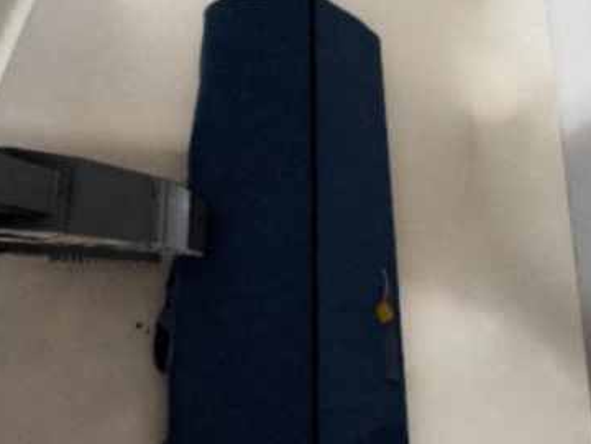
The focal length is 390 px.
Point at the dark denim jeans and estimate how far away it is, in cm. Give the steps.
Position in the image: (306, 71)
Opposite edges: (164, 305), (398, 290)
Span in the image = √((398 - 164)² + (305 - 290)²) = 234 px
Physical span ≈ 13.5 cm
Depth = focal length × physical span / span in the image = 390 × 13.5 / 234 = 22.5 cm
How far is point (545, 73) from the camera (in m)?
0.370
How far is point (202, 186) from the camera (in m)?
0.209
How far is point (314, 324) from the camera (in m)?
0.190
